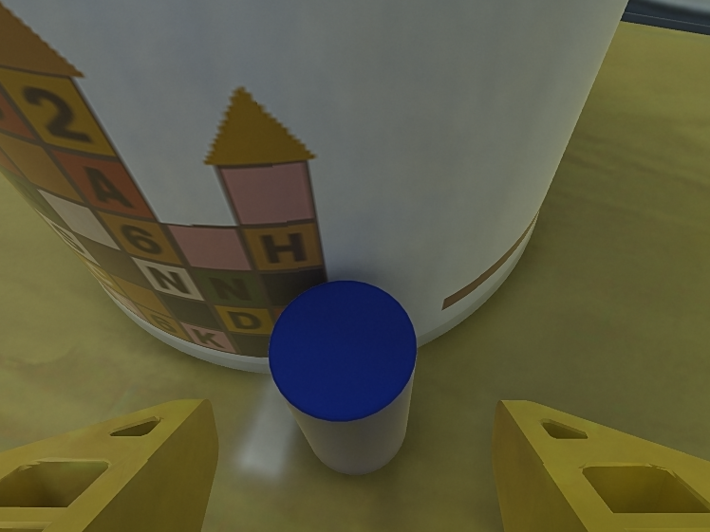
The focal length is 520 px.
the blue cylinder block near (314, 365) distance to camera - 9.8 centimetres
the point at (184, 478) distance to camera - 8.1 centimetres
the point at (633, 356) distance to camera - 15.6 centimetres
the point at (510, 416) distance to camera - 7.9 centimetres
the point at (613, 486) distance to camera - 6.7 centimetres
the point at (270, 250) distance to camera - 10.1 centimetres
